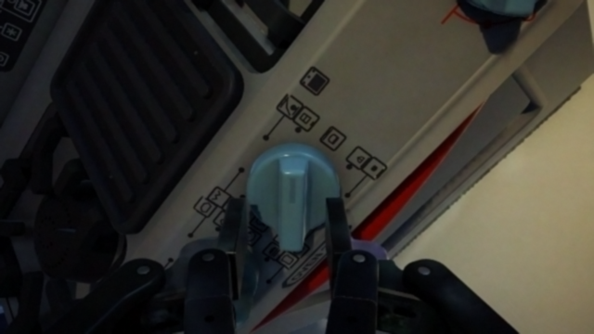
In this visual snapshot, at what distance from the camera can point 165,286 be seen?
0.138 meters

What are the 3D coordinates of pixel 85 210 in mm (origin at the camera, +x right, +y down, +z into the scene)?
(-127, 26, 278)

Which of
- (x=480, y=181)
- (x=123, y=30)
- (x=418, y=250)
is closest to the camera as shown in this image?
(x=123, y=30)

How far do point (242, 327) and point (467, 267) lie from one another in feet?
1.054

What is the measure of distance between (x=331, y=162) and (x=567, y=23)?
185 millimetres

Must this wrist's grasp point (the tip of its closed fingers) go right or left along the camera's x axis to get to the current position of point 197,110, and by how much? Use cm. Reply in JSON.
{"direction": "left", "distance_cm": 4.2}

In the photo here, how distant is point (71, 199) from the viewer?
0.280 metres

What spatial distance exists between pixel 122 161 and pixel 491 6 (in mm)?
185

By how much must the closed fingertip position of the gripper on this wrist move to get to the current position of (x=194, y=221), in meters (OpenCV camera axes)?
(-0.044, 0.005, 0.026)

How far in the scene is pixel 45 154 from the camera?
0.278 m

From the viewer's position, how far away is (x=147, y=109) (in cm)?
23.2

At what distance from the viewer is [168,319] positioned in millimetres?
139

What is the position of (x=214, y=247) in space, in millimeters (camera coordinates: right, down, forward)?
(-28, 27, 155)

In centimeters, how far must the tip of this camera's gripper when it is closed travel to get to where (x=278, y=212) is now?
0.7

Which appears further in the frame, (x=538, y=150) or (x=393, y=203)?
(x=538, y=150)

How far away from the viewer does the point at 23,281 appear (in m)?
0.276

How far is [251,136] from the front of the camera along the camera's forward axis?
195 mm

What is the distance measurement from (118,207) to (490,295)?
1.293ft

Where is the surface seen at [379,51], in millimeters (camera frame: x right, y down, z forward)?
(32, -45, 178)

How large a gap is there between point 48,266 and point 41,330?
4.5cm

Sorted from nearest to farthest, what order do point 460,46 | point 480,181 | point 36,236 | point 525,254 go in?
1. point 460,46
2. point 36,236
3. point 525,254
4. point 480,181

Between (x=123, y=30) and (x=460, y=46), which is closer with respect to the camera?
(x=460, y=46)

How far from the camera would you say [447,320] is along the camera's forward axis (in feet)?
0.406

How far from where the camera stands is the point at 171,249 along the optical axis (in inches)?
8.71

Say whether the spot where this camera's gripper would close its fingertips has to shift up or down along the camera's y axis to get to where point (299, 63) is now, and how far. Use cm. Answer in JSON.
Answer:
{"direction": "up", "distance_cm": 6.1}

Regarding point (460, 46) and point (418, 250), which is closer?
point (460, 46)

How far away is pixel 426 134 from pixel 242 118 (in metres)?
0.078
